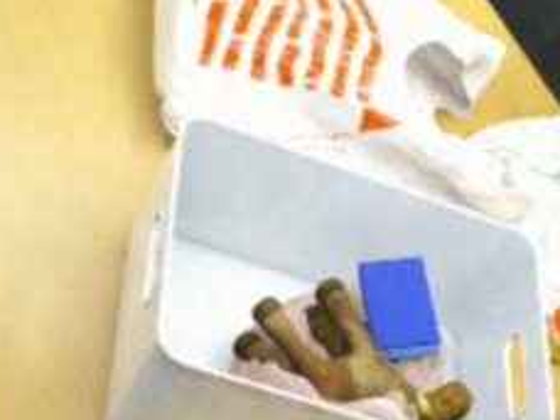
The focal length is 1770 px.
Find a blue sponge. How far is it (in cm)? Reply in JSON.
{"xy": [411, 332], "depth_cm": 165.7}
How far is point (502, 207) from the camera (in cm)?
189.5
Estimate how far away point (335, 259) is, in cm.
178.0
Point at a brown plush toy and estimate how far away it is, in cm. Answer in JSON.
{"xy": [377, 377], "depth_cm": 161.5}
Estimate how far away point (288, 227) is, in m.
1.748
